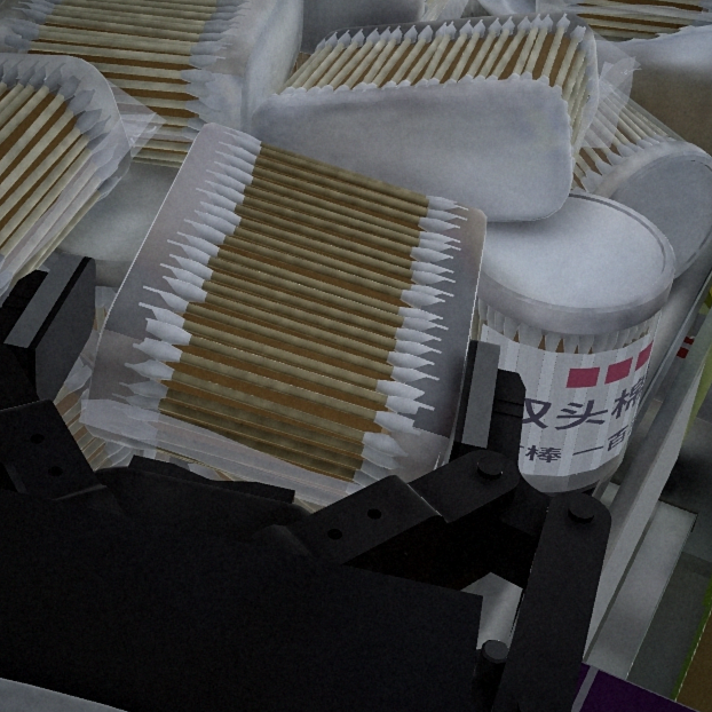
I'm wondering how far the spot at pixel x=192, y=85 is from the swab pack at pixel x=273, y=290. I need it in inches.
3.7 inches
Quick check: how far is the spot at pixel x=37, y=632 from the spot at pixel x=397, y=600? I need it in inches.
1.4 inches
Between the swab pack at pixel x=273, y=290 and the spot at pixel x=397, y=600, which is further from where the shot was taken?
The swab pack at pixel x=273, y=290
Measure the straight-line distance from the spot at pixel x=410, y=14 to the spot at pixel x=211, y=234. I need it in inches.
6.2 inches
